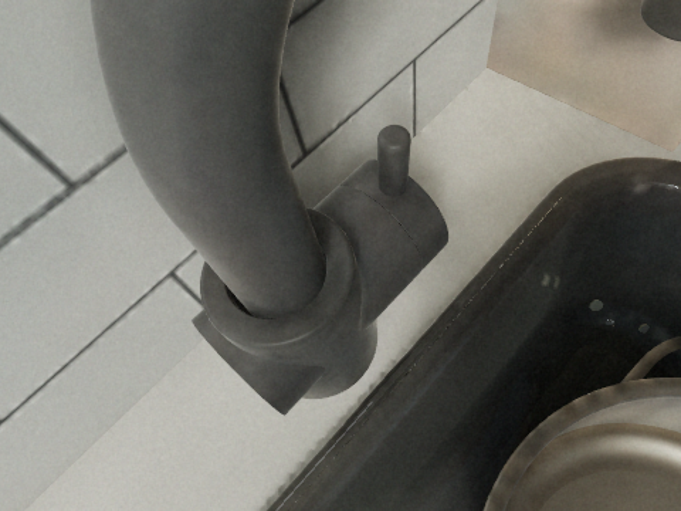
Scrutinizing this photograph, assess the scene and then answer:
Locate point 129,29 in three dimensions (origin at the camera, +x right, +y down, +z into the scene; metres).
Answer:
(-0.019, -0.021, 0.042)

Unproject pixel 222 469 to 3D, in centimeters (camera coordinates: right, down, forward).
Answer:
(-3.3, 6.0, 12.8)

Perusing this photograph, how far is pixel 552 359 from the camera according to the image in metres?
0.181

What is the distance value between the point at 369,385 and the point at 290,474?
0.032 meters

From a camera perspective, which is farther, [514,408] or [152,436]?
[514,408]

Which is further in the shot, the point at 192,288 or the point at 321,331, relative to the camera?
the point at 192,288

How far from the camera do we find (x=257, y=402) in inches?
5.31

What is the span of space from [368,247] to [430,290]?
0.143 ft

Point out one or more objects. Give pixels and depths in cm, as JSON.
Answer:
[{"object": "tap spout", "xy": [199, 66], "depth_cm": 4.4}, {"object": "tap lever", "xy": [382, 182], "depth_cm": 10.7}]

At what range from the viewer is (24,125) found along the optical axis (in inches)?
2.91

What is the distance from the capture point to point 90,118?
8.1cm

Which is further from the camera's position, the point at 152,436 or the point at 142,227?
the point at 152,436

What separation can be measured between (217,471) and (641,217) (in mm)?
156

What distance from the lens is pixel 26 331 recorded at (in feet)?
0.318

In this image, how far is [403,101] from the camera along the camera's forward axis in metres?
0.152

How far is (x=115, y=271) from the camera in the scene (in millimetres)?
105

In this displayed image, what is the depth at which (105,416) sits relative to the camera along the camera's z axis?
0.134 meters

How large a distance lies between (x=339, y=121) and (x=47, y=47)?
7.8 centimetres
